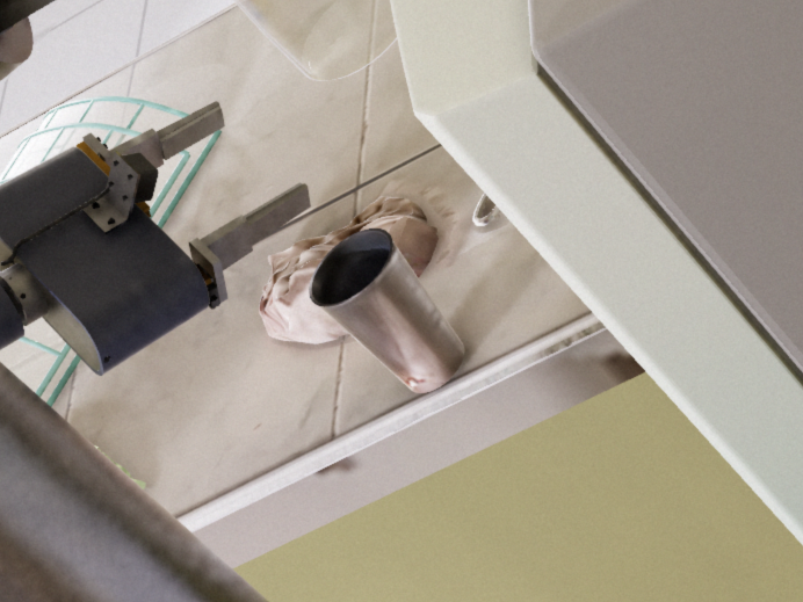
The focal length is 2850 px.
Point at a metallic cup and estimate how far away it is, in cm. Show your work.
Pixel: (397, 328)
Edges: (331, 249), (460, 366)
Size in pixels = sqrt((460 - 331)**2 + (366 - 249)**2) = 174 px
True size ~ 11.4 cm
Depth = focal length * true size / size in pixels = 2850 * 11.4 / 174 = 186.7 cm
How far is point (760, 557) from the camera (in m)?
2.187
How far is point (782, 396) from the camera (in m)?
0.973
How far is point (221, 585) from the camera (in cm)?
159.8
